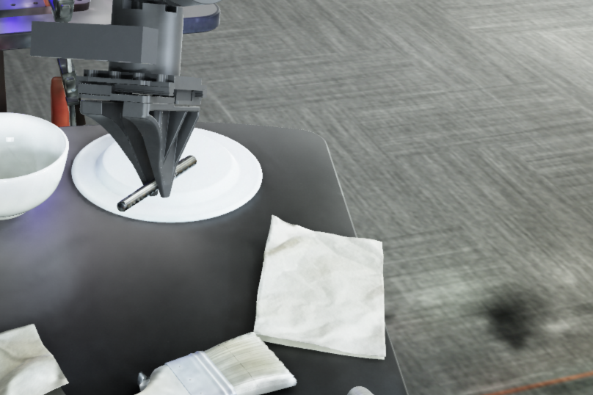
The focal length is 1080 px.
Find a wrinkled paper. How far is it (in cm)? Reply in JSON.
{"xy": [310, 285], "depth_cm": 92.7}
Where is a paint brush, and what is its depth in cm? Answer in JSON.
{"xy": [169, 382], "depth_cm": 80.4}
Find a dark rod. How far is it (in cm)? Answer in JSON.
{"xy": [150, 186], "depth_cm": 88.3}
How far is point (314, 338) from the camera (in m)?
0.864
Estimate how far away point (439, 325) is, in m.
2.036
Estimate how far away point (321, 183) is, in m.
1.088
